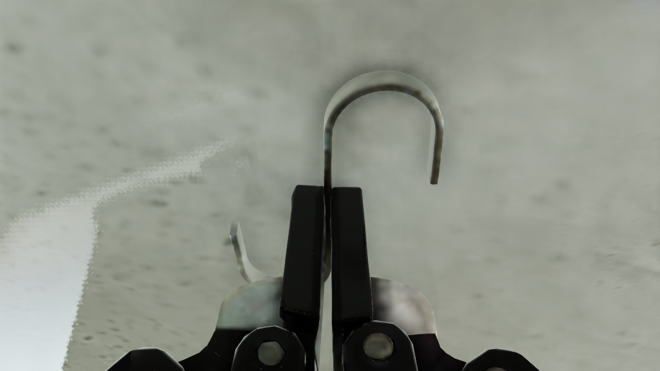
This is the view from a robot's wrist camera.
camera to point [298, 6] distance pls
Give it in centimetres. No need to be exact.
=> 10
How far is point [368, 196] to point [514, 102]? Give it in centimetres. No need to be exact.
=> 4
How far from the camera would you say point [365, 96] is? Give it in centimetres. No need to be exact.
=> 12
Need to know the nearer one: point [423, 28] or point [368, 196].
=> point [423, 28]
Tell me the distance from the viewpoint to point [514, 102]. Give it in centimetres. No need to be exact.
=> 12
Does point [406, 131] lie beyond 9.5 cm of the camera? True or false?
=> True.
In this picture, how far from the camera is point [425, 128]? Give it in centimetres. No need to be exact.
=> 12
